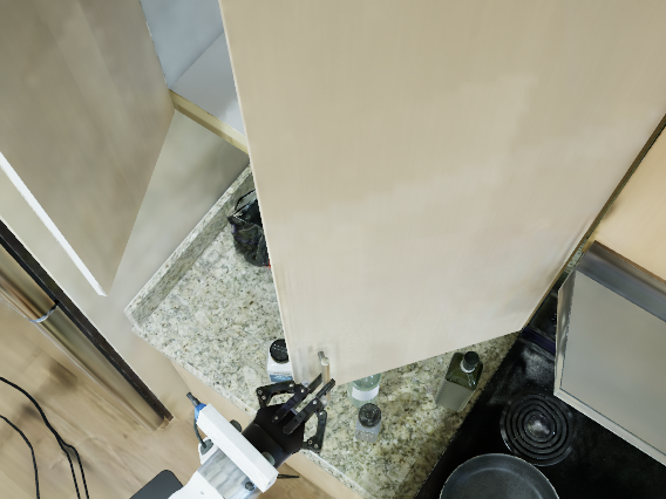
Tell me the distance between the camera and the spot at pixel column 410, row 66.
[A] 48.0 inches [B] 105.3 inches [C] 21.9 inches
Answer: [C]
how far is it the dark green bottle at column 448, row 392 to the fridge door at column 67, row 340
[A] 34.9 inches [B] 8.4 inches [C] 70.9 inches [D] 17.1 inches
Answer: [A]
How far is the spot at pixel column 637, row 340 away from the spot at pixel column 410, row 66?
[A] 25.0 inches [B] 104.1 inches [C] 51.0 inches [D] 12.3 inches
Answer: [A]
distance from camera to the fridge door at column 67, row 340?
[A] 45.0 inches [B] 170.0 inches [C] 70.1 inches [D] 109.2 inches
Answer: [C]
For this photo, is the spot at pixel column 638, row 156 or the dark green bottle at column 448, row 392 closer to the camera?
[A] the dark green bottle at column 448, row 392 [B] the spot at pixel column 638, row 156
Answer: [B]
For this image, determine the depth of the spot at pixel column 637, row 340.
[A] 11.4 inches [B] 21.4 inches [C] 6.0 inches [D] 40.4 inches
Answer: [D]
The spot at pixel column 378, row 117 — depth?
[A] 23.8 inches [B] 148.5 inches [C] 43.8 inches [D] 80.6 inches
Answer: [A]
